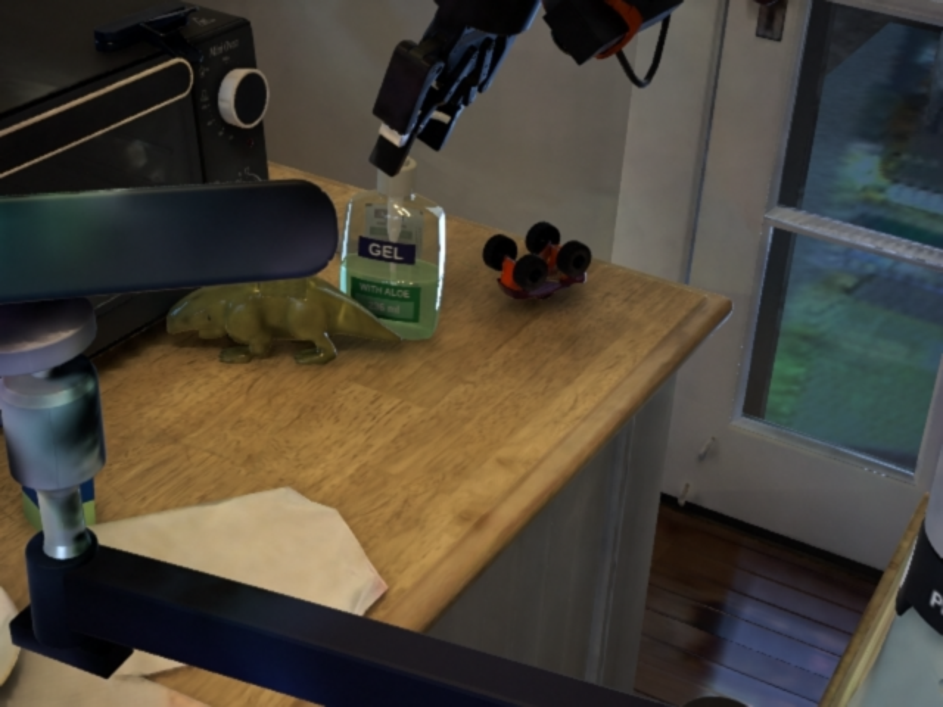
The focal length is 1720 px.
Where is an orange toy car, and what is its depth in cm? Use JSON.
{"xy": [551, 276], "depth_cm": 131.0}
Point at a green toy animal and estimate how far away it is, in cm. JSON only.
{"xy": [273, 312], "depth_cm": 120.1}
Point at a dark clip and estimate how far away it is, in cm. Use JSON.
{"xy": [173, 15], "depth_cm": 114.7}
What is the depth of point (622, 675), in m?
1.507
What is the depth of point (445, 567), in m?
1.025
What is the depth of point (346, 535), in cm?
103.6
